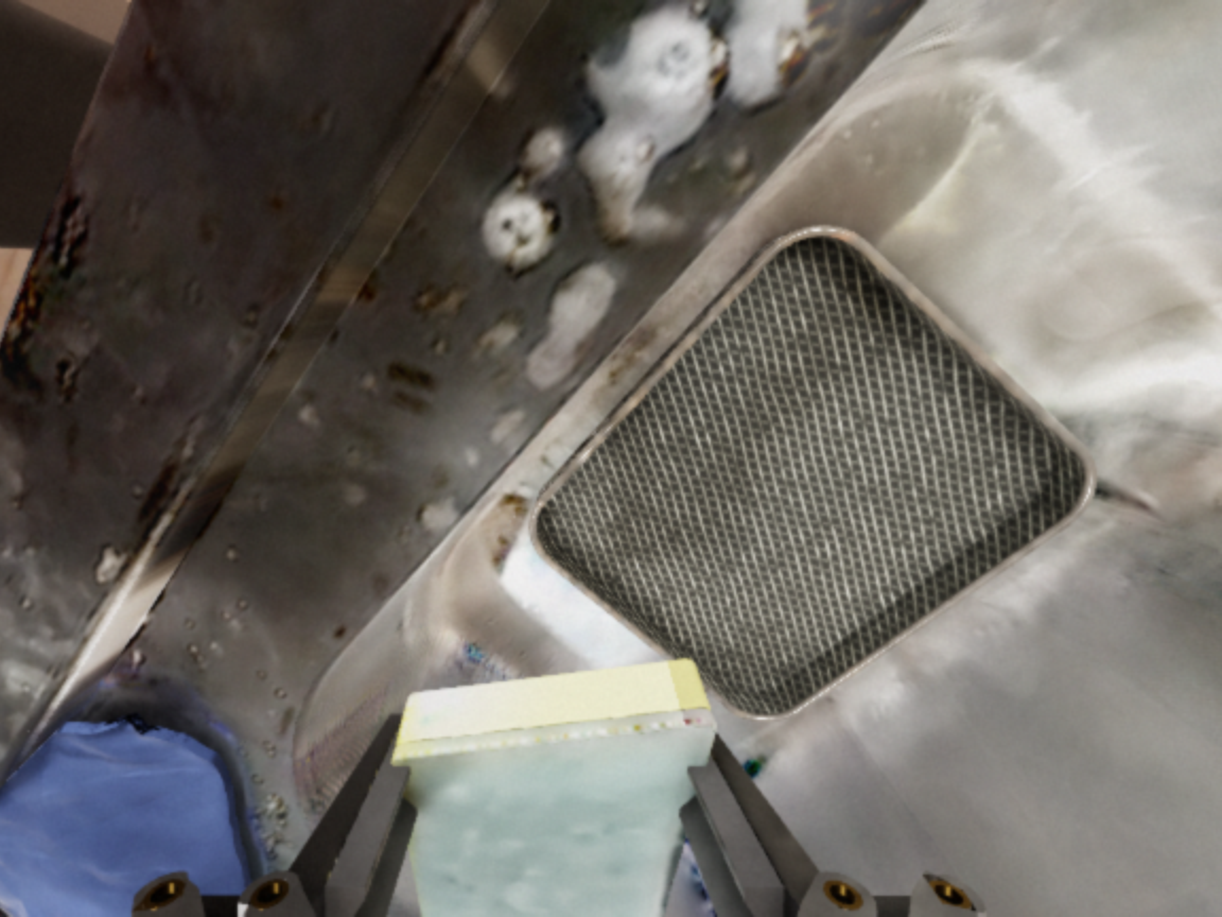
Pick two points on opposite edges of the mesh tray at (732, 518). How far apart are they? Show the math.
Actual size: about 23.1 cm
Edges: (659, 359), (936, 617)
Size in the image = sqrt((936 - 659)^2 + (617 - 359)^2) = 379 px
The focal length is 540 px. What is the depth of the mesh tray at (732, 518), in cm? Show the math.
Distance from the camera = focal length * actual size / size in the image = 540 * 23.1 / 379 = 32.9 cm
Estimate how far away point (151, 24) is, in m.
0.125
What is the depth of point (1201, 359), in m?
0.275
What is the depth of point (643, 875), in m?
0.161
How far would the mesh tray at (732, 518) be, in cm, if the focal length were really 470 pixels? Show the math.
Distance from the camera = focal length * actual size / size in the image = 470 * 23.1 / 379 = 28.6 cm
